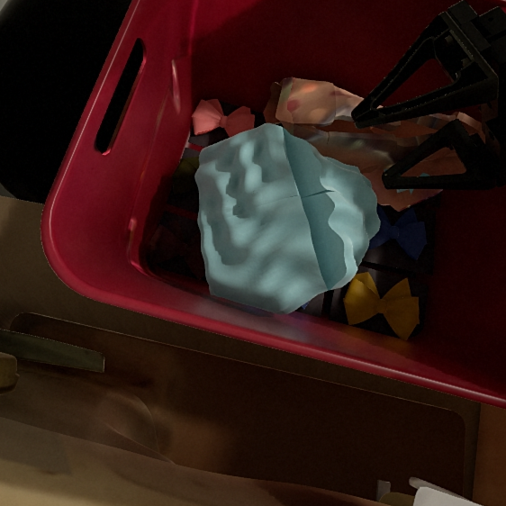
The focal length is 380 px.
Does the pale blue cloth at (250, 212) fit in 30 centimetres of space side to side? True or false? True.
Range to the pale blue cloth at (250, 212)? Approx. 28.6 centimetres.
